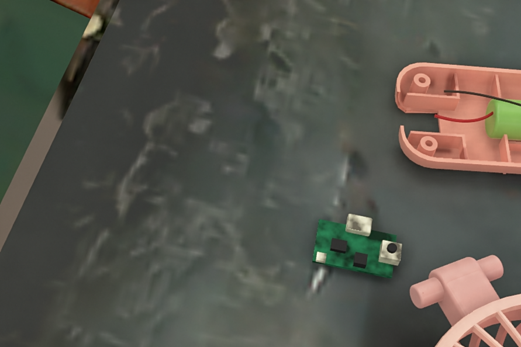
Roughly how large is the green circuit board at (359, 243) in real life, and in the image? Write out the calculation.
Actual span ≈ 2.8 cm
Opposite edges: (316, 234), (401, 252)
Apparent span = √((401 − 316)² + (252 − 234)²) = 87 px
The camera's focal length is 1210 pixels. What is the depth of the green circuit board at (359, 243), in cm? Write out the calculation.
Depth = focal length × actual span / apparent span = 1210 × 2.8 / 87 = 38.9 cm
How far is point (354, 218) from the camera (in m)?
0.392
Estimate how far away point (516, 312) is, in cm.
35.1
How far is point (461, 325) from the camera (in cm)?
33.4
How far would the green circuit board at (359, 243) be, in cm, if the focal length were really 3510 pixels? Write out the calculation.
Depth = focal length × actual span / apparent span = 3510 × 2.8 / 87 = 113.0 cm
